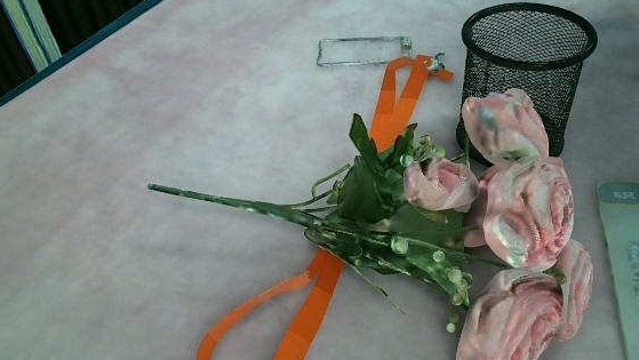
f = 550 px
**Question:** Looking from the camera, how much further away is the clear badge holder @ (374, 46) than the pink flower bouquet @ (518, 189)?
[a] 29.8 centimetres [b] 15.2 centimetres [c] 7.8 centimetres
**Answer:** [a]

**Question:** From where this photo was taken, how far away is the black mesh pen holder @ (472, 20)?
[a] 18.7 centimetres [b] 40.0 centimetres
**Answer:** [b]

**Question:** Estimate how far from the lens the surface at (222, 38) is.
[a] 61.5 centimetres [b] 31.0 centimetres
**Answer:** [a]

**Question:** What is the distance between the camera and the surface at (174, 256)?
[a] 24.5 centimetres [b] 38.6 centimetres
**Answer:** [b]

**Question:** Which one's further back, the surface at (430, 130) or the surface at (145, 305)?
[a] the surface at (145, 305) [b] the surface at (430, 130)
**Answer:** [b]

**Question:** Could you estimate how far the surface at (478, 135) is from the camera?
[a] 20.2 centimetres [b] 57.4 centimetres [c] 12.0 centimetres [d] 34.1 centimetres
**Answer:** [d]

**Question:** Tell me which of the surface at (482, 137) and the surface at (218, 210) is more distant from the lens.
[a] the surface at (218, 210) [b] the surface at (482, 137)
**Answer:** [a]

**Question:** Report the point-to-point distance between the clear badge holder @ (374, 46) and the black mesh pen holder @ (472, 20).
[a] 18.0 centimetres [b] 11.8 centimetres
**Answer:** [a]

